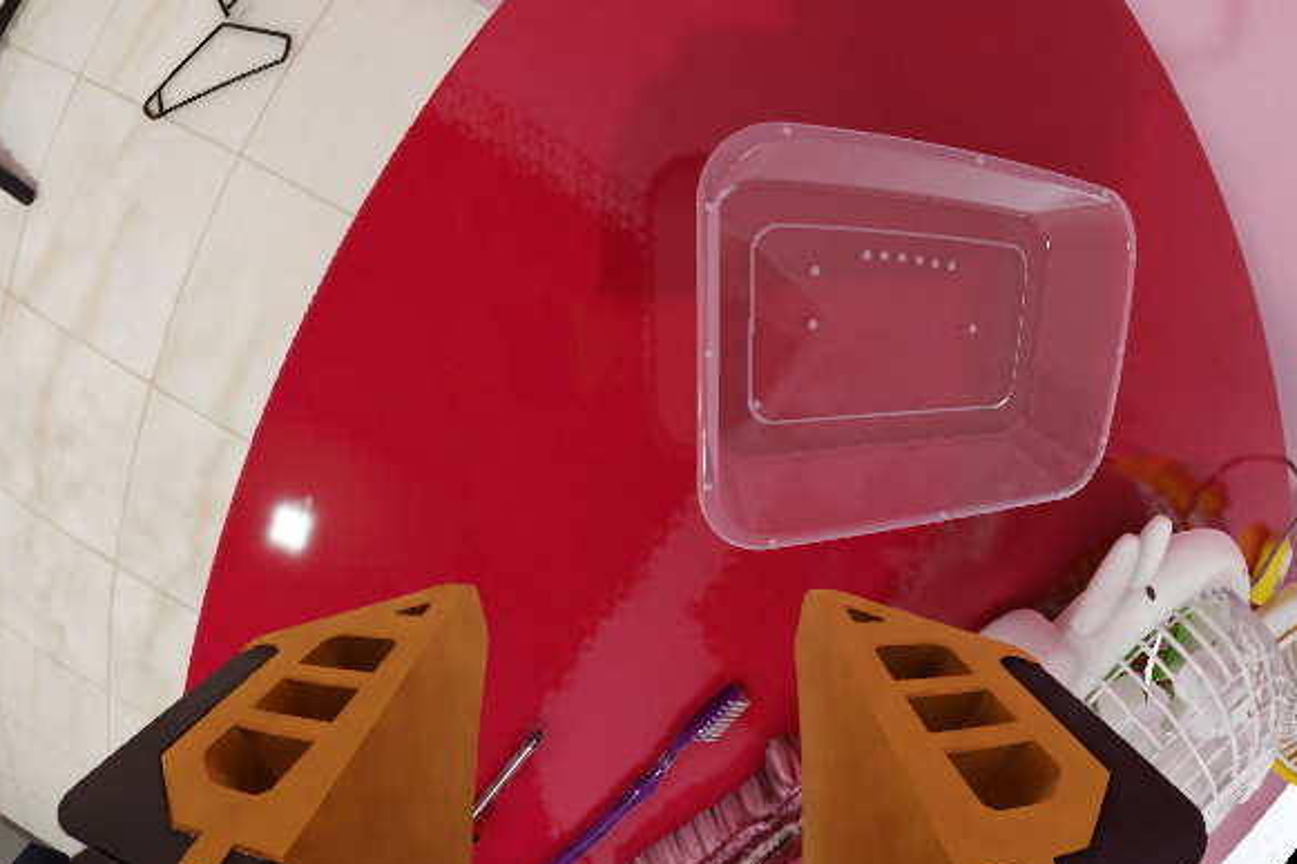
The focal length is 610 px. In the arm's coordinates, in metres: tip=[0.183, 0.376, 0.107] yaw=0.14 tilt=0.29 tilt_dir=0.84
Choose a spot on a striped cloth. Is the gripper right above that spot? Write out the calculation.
Striped cloth: at (757, 849)
Spot straight below the gripper: (578, 415)
Error right in the image ~ 0.077 m
Error up in the image ~ -0.230 m
Image right, in the arm's axes = (cos(yaw), sin(yaw)) = (cos(0.14), sin(0.14)) = (0.990, 0.140)
Image up, in the arm's axes = (-sin(yaw), cos(yaw)) = (-0.140, 0.990)
Move = error right * image right + error up * image up = 0.077 * (0.990, 0.140) + (-0.230) * (-0.140, 0.990) = (0.108, -0.217) m
Target = tip + move = (0.183, 0.376) + (0.108, -0.217) = (0.291, 0.159) m
Length of the move = sqrt(0.108**2 + (-0.217)**2) = 0.242 m
Lined up (within 0.02 m)? 0.242 >= 0.02, so no
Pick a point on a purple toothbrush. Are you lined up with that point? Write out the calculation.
Purple toothbrush: at (726, 704)
Spot straight below the gripper: (578, 415)
Error right in the image ~ 0.054 m
Error up in the image ~ -0.125 m
Image right, in the arm's axes = (cos(yaw), sin(yaw)) = (cos(0.14), sin(0.14)) = (0.990, 0.140)
Image up, in the arm's axes = (-sin(yaw), cos(yaw)) = (-0.140, 0.990)
Move = error right * image right + error up * image up = 0.054 * (0.990, 0.140) + (-0.125) * (-0.140, 0.990) = (0.071, -0.116) m
Target = tip + move = (0.183, 0.376) + (0.071, -0.116) = (0.254, 0.260) m
Length of the move = sqrt(0.071**2 + (-0.116)**2) = 0.136 m
Lined up (within 0.02 m)? 0.136 >= 0.02, so no
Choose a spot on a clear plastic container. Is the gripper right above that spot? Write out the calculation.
Clear plastic container: at (865, 358)
Spot straight below the gripper: (578, 415)
Error right in the image ~ 0.098 m
Error up in the image ~ 0.017 m
Image right, in the arm's axes = (cos(yaw), sin(yaw)) = (cos(0.14), sin(0.14)) = (0.990, 0.140)
Image up, in the arm's axes = (-sin(yaw), cos(yaw)) = (-0.140, 0.990)
Move = error right * image right + error up * image up = 0.098 * (0.990, 0.140) + 0.017 * (-0.140, 0.990) = (0.095, 0.031) m
Target = tip + move = (0.183, 0.376) + (0.095, 0.031) = (0.278, 0.407) m
Length of the move = sqrt(0.095**2 + 0.031**2) = 0.100 m
Lined up (within 0.02 m)? 0.100 >= 0.02, so no
